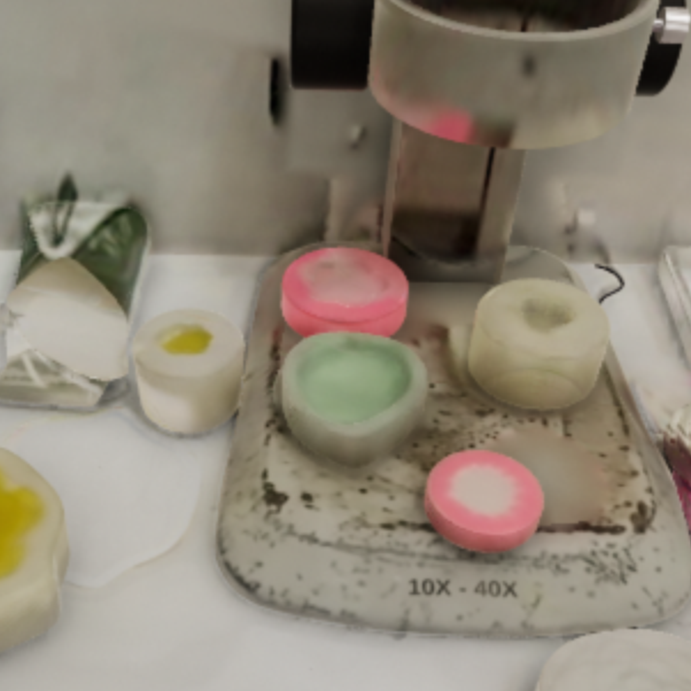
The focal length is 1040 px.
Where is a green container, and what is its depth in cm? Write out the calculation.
Pixel: (327, 407)
Edges: (282, 400), (424, 400)
Apparent size = 424 - 282 = 142 px
Physical size ~ 5.9 cm
Depth = focal length * physical size / apparent size = 1040 * 5.9 / 142 = 43.2 cm
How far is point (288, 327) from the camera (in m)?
0.492
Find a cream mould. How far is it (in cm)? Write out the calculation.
Pixel: (568, 338)
Edges: (473, 325), (601, 362)
Apparent size = sqrt((601 - 473)**2 + (362 - 325)**2) = 133 px
Physical size ~ 5.6 cm
Depth = focal length * physical size / apparent size = 1040 * 5.6 / 133 = 43.8 cm
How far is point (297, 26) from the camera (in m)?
0.416
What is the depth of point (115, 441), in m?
0.470
